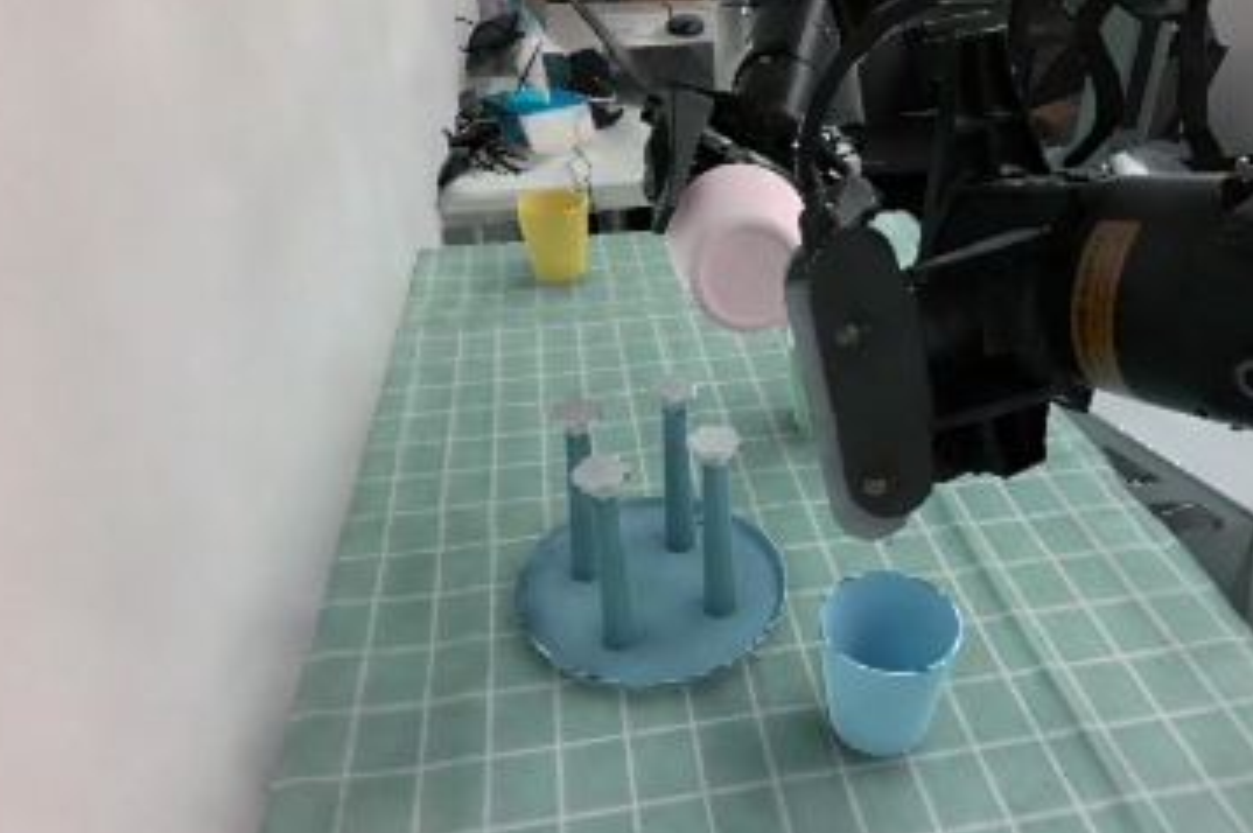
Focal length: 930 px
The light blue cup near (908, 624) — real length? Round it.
10 cm
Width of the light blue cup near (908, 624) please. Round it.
7 cm
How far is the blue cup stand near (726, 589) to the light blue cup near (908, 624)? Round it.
12 cm
